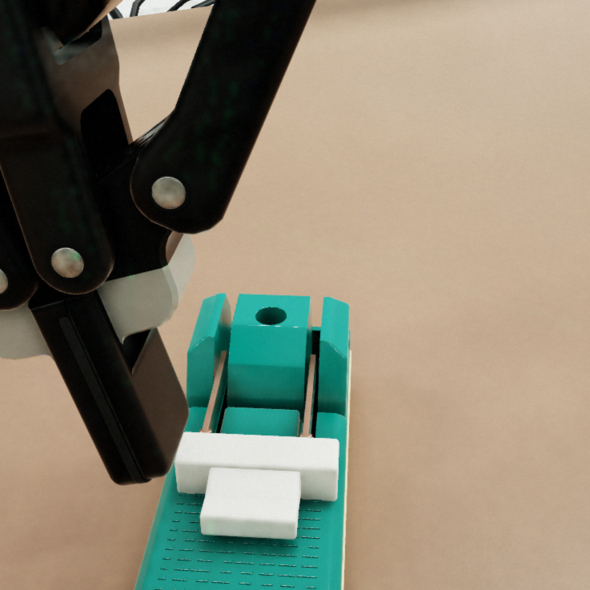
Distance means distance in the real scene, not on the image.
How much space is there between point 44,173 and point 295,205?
280 millimetres

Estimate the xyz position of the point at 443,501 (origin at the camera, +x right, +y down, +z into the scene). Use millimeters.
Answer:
(42, 58, 244)

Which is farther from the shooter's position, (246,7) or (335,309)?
(335,309)

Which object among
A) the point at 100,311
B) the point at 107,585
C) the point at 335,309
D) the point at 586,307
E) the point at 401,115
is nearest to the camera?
the point at 100,311

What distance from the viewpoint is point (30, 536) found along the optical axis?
0.234 meters

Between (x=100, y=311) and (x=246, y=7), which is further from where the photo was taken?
(x=100, y=311)

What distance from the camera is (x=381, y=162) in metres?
0.437

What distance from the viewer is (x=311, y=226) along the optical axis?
38.0 centimetres

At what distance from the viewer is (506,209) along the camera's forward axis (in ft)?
1.286

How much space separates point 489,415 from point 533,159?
0.203 m

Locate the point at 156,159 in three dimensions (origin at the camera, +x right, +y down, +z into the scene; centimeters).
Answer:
(-1.9, -1.9, 11.9)

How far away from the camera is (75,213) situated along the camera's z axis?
0.123m

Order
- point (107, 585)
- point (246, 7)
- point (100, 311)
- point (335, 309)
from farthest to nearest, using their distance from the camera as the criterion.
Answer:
point (335, 309) > point (107, 585) > point (100, 311) > point (246, 7)

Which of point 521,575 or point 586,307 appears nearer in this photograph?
point 521,575

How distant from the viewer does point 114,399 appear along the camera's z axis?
5.58 inches

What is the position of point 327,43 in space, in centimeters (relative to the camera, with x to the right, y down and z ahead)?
(2.2, -17.6, 60.6)

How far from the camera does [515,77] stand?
1.778ft

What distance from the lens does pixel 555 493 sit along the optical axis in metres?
0.246

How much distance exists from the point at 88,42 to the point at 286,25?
3.9cm

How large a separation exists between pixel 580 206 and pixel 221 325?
21.7 centimetres

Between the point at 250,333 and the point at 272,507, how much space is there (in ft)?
0.192

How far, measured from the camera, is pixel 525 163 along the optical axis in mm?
433
